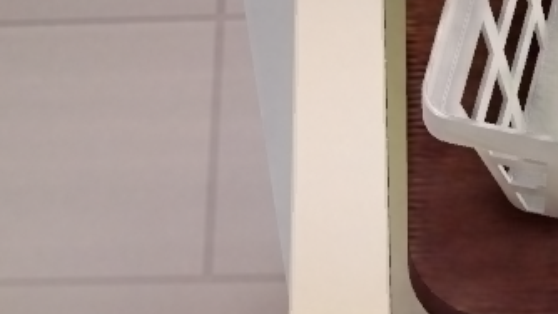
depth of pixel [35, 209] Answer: 142 cm
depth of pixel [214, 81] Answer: 148 cm
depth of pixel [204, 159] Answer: 143 cm
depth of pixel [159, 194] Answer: 142 cm
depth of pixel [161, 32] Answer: 152 cm
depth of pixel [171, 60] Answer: 150 cm
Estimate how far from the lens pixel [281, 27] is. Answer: 32 cm
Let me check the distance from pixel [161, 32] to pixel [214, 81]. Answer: 9 cm
